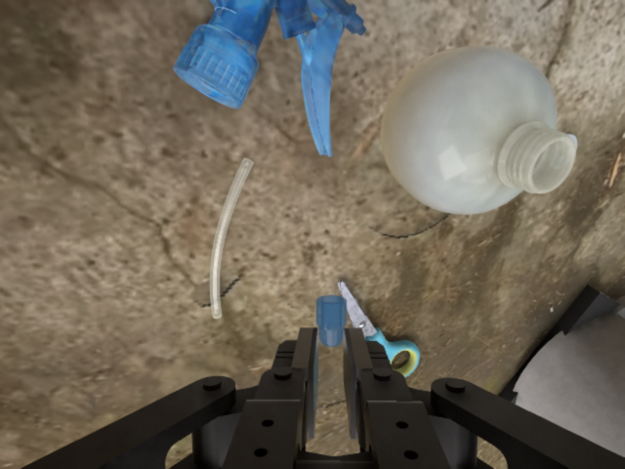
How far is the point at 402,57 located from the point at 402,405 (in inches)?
7.13

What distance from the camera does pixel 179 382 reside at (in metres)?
0.26

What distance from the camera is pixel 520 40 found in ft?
0.77

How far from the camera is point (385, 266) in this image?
0.907 feet

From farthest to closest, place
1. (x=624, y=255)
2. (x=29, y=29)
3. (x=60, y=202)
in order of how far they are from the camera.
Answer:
(x=624, y=255) → (x=60, y=202) → (x=29, y=29)

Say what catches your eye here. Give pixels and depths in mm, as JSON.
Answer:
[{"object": "white plastic bottle", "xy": [502, 130], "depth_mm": 173}, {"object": "clear tube", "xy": [232, 201], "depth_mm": 209}]

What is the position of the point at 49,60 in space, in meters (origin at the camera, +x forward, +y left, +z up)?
(0.161, 0.102, 0.068)

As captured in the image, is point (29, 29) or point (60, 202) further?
point (60, 202)

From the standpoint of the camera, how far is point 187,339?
0.24 m

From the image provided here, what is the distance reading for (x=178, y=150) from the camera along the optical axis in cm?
19.4

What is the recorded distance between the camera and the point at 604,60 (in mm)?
266

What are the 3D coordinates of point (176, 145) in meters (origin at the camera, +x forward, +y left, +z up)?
(0.192, 0.063, 0.041)

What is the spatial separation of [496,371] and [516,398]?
36 millimetres

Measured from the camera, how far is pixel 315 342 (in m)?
0.14

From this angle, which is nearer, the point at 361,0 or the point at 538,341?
the point at 361,0

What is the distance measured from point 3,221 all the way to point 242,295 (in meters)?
0.12

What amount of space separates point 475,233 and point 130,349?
0.773 ft

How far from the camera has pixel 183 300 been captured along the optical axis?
0.23 metres
